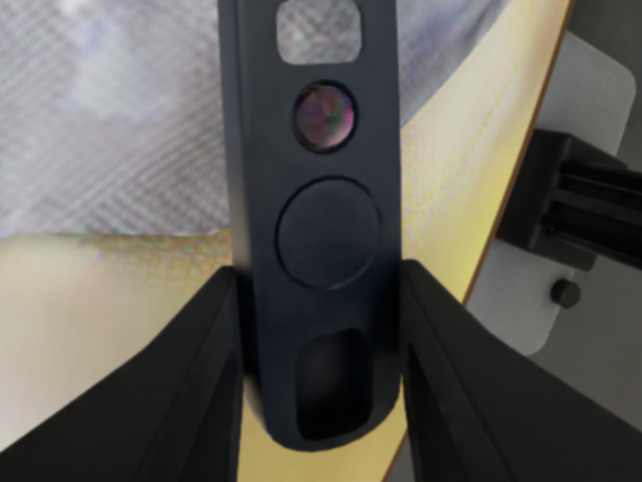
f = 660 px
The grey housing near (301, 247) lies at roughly 10.5cm from the camera.
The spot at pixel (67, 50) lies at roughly 14.9cm from the camera.
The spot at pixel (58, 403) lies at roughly 20.2cm from the camera.
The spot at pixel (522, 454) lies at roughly 5.7cm from the camera.
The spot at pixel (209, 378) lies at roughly 8.7cm from the camera.
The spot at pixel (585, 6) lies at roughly 106.7cm from the camera.
